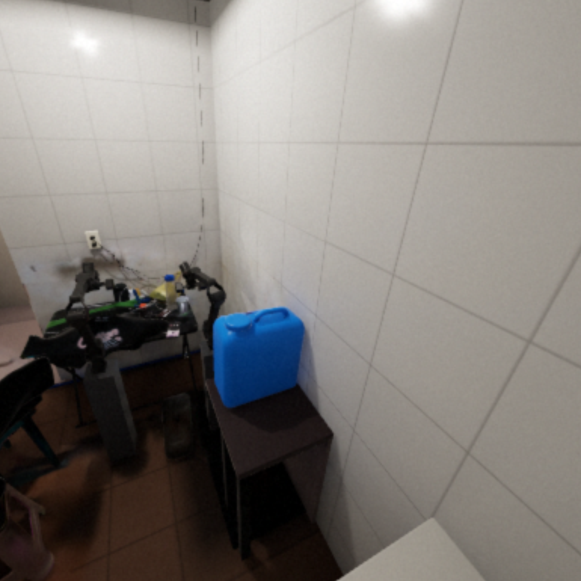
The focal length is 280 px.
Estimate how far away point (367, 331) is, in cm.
85.0
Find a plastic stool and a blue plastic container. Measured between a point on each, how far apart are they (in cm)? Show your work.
Plastic stool: pixel (20, 557), depth ≈ 114.4 cm
Blue plastic container: pixel (246, 355), depth ≈ 109.7 cm
Difference in the image plane ≈ 124.9 cm
Depth difference = 114.4 − 109.7 = 4.7 cm
Distance = √(difference in the image plane² + depth difference²) = √(124.9² + 4.7²) = 125.0 cm
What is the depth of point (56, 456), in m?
1.65
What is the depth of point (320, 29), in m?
0.82
